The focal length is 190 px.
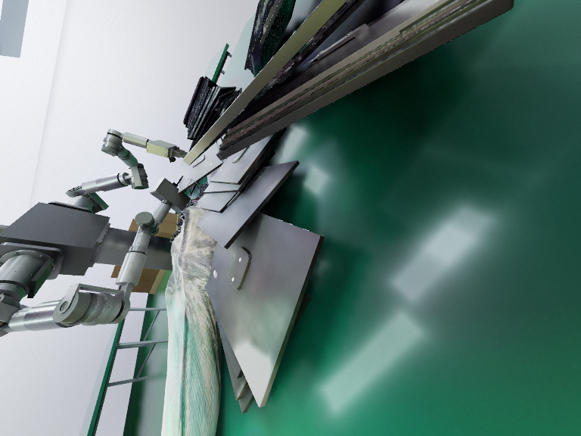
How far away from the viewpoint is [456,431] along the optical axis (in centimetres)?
17.3

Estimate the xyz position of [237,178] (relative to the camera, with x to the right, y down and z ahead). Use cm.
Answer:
(-15.1, -11.3, 54.3)

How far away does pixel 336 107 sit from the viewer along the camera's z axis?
1.428ft

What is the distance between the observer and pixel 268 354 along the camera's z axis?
0.275 meters

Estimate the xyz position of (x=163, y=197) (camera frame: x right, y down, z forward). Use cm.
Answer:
(-56.4, -8.9, 85.2)

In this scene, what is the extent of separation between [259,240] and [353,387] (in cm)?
26.4

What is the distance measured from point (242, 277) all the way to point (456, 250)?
1.102ft

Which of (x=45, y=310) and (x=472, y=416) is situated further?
(x=45, y=310)

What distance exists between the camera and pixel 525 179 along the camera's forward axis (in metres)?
0.184

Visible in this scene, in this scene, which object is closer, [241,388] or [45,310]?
[241,388]

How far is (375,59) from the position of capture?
0.468 ft

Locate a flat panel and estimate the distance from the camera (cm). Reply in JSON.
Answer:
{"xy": [237, 188], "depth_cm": 51.1}

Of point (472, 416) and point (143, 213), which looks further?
point (143, 213)

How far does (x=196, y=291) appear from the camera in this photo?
1.809 ft

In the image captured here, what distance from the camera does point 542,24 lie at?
0.207 metres

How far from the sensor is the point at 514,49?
220 mm

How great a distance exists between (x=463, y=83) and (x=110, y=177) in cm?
152.1

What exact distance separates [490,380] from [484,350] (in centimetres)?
2.2
